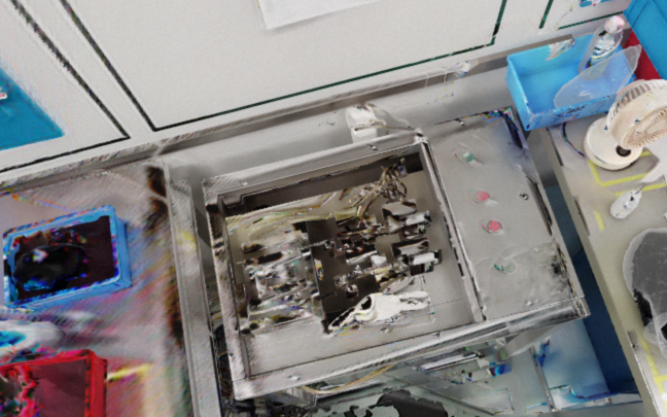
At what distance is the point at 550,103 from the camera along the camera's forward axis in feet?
4.052

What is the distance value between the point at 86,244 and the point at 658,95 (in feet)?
3.737

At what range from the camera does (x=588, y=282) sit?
5.301 ft

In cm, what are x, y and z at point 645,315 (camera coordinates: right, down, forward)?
(60.3, 20.8, 101.8)

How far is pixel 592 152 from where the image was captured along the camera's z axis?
45.27 inches

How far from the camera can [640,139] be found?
3.414 feet

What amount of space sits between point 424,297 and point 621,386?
0.796 meters

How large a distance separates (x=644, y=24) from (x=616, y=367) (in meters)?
0.957

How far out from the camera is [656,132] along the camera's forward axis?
40.60 inches

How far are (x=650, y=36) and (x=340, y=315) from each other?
2.812ft

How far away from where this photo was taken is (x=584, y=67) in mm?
1223

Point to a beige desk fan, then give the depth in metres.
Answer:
(641, 122), 0.976 metres

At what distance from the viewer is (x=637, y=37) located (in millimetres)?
1147

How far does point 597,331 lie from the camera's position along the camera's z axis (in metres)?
1.621

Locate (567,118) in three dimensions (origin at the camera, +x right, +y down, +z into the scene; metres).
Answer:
(0.516, -0.193, 1.205)
